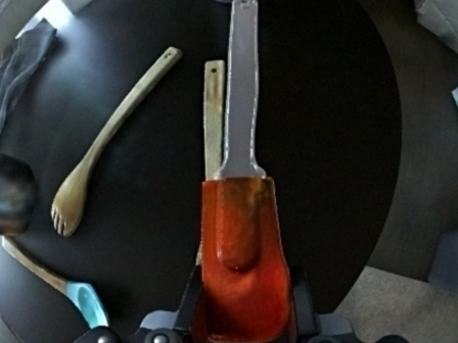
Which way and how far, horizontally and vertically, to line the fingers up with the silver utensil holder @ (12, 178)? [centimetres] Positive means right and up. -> -35, +2
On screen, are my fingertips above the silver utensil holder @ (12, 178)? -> no
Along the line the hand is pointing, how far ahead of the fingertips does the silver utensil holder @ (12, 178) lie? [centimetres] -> 9
